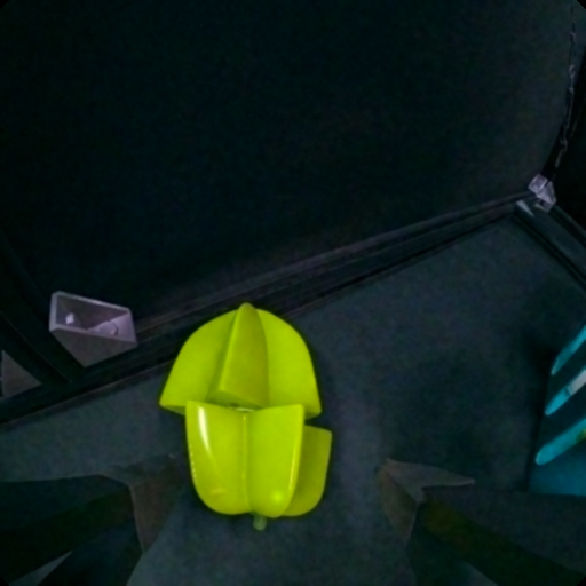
<question>Is it the point at <218, 111> or the point at <382, 316> that's farther from the camera?</question>
<answer>It would be the point at <382, 316>.</answer>
<question>The point at <76, 293> and the point at <330, 330>: how much farther off is the second one?</question>
<answer>It's 5.3 cm deeper.</answer>
<question>I need to know which of the yellow-green toy at <271, 444> and the point at <164, 280> is farther from the camera.</question>
<answer>Looks like the point at <164, 280>.</answer>
<question>Please tell me the depth of the point at <346, 372> as seen from the camera.</question>
<answer>The camera is 12.9 cm from the point at <346, 372>.</answer>
<question>I need to know: is the point at <259, 144> over 5 cm from the camera? Return a boolean.</question>
<answer>true</answer>
<question>What distance separates the yellow-green toy at <271, 444> from the point at <76, 293>?</question>
<answer>Best guess: 9.6 cm.</answer>
